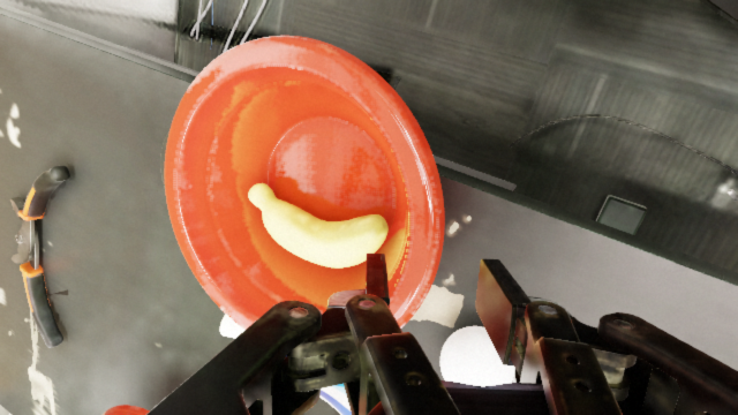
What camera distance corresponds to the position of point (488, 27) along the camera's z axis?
2.908ft

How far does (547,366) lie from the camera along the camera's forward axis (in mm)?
94

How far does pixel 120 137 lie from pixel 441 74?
0.730m

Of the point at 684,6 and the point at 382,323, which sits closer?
the point at 382,323

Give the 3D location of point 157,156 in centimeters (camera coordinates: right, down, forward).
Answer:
(-16.4, -4.0, 34.1)

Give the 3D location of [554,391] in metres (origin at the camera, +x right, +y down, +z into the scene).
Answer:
(0.036, 0.036, 0.086)

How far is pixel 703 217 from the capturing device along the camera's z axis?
31.78 inches

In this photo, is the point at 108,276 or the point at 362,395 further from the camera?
the point at 108,276

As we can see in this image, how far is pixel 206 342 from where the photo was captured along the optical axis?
36.9 centimetres

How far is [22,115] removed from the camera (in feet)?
1.328

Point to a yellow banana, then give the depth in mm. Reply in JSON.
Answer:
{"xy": [339, 246], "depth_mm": 253}

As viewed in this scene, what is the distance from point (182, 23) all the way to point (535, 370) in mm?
1357

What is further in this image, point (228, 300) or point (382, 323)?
point (228, 300)

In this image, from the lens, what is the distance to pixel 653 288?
0.215 m

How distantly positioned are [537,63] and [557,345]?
2.868 ft

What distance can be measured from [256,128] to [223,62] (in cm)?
5.2

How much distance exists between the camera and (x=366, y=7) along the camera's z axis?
38.74 inches

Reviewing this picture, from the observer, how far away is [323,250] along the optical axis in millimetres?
257
